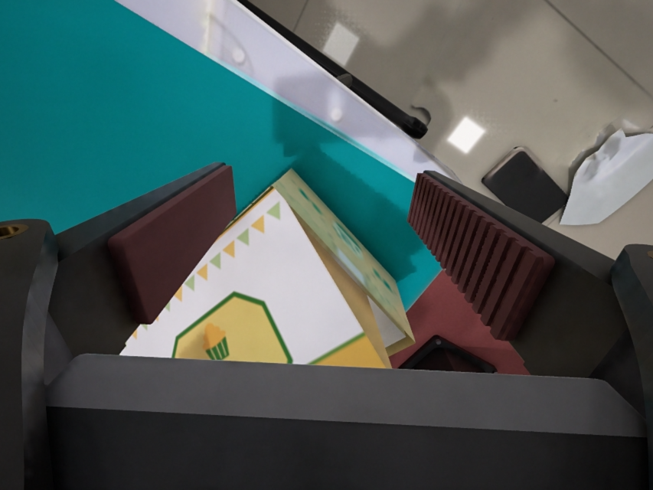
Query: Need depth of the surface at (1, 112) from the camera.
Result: 166 millimetres
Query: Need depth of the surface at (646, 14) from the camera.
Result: 426 millimetres
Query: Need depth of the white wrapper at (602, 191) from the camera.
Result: 501 millimetres
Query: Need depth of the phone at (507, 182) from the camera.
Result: 522 millimetres
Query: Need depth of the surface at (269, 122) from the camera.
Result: 171 millimetres
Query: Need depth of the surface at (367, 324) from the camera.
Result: 130 millimetres
